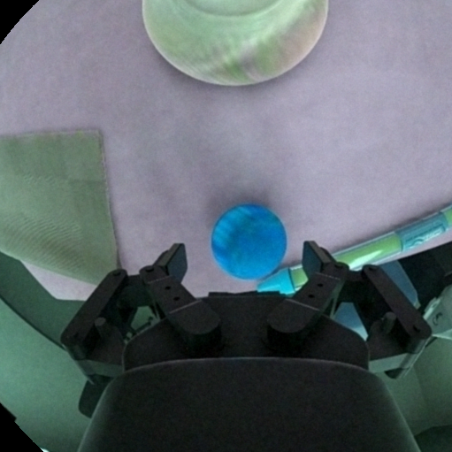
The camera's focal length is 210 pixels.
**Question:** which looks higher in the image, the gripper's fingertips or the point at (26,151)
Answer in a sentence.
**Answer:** In the image, the point at (26,151) appears higher than the gripper's fingertips.

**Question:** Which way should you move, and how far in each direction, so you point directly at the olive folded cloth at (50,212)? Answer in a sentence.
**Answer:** The move is 24.0cm left and 2.6cm up.

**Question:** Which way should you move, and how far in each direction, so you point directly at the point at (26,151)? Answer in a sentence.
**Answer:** The move is 24.3cm left and 10.3cm up.

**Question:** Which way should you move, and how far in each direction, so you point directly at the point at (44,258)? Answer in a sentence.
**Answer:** The move is 29.9cm left and 4.5cm down.

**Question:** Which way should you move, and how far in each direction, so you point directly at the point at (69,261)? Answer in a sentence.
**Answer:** The move is 24.2cm left and 4.6cm down.

